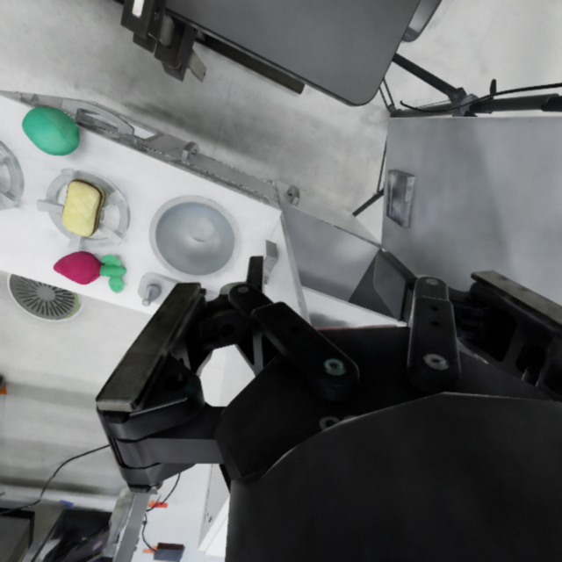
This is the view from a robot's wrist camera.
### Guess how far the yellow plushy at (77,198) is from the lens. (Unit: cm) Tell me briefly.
Close to 46.9 centimeters.

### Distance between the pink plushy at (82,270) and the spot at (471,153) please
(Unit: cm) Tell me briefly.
~61.5 centimeters

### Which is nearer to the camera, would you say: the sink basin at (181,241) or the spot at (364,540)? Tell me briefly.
The spot at (364,540) is closer.

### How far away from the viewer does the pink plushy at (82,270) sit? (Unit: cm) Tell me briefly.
Roughly 54.9 centimeters from the viewpoint.

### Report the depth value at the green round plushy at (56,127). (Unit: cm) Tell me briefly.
Roughly 43.7 centimeters.

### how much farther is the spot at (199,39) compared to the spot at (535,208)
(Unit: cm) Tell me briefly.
Around 49.1 centimeters deeper.

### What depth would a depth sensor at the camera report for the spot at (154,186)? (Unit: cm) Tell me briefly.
I'd say 53.1 centimeters.

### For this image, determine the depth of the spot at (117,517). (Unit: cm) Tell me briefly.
149.3 centimeters from the camera.

